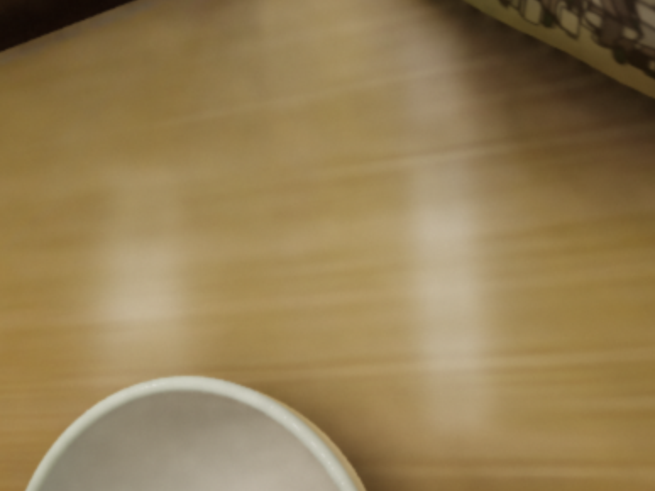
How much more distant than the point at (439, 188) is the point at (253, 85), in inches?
1.7
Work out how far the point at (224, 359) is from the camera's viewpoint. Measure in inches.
8.5
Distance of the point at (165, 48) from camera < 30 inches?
yes
